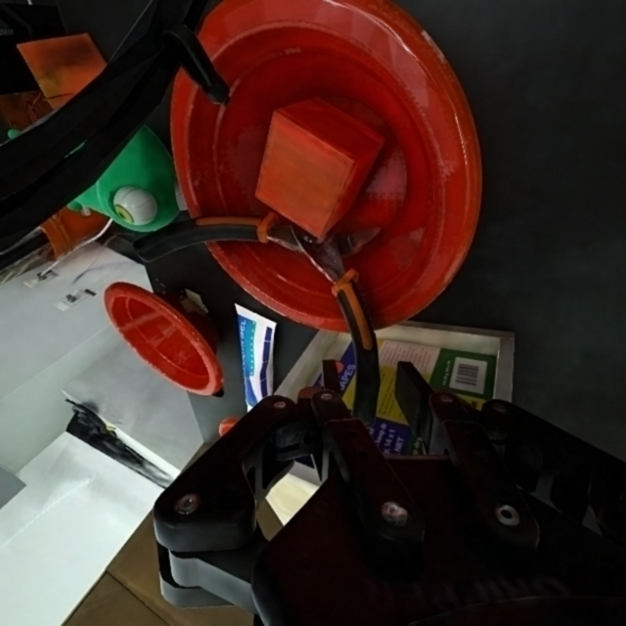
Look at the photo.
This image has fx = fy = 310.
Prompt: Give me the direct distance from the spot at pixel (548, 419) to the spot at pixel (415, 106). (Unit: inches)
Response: 9.7 in

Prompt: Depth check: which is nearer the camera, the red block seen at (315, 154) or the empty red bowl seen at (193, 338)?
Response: the red block

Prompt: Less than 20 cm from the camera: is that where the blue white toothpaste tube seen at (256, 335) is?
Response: no

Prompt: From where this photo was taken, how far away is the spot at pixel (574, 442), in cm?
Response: 9.8 cm

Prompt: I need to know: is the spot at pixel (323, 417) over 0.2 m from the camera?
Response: no

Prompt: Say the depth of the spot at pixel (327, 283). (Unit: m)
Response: 0.222 m

